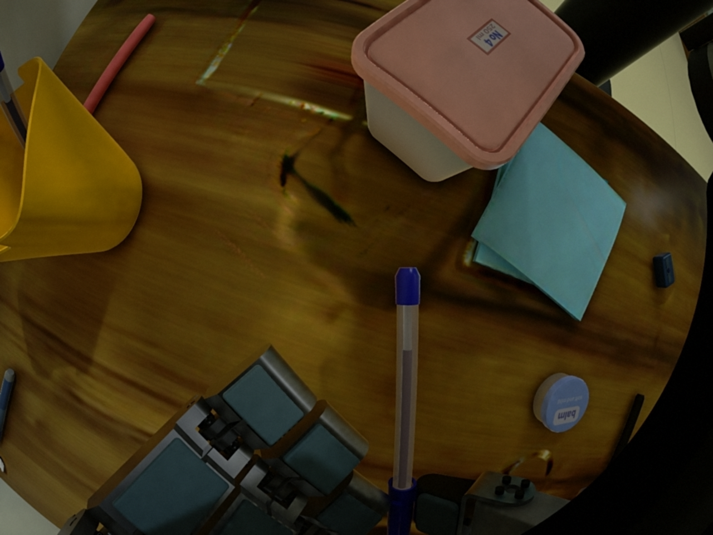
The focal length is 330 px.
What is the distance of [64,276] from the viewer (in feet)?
0.538

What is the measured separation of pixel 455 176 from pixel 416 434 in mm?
156

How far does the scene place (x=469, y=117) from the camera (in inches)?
4.19

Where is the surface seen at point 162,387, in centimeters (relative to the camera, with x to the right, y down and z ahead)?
(-12.0, 7.4, 16.8)

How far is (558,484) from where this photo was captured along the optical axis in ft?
0.602

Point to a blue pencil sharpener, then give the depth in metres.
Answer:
[665,266], 0.180 metres

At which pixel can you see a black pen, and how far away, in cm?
(629, 428), 18.0 cm

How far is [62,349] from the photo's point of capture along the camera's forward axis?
163 mm

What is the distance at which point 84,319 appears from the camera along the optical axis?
6.49 inches

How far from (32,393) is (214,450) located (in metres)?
0.236

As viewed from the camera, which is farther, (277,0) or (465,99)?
(277,0)

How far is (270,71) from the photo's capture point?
17.5 centimetres

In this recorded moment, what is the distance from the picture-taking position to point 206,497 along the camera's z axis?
7.1cm

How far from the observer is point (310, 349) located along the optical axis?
174mm

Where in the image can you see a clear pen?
[405, 344]

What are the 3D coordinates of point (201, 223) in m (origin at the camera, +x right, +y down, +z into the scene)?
(-0.089, -0.025, 0.171)

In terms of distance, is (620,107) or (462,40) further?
(620,107)

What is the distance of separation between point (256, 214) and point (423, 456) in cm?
17.6

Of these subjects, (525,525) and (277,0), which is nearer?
(525,525)

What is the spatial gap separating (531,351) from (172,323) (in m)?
0.220
